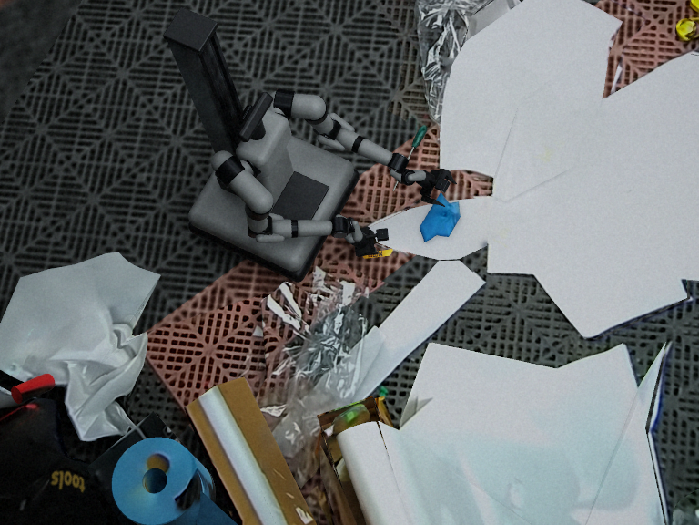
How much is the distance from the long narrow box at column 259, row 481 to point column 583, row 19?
Around 215 cm.

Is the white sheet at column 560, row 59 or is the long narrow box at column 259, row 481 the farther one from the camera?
The white sheet.

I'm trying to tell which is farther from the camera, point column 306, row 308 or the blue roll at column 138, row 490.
Point column 306, row 308.

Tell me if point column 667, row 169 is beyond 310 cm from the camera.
Yes.

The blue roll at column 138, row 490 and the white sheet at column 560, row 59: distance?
Around 227 cm.

